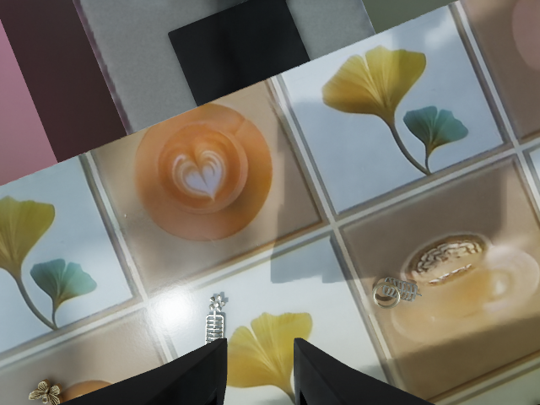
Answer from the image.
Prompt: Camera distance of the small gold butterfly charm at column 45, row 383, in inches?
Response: about 4.4 in

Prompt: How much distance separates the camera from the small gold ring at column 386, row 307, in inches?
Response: about 4.3 in

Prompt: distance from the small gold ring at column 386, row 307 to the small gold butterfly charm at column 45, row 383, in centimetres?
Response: about 17.0 cm

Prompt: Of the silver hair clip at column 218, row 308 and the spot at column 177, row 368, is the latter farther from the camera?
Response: no

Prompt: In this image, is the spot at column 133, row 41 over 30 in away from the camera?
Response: no

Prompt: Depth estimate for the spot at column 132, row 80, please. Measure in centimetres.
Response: about 37.5 cm

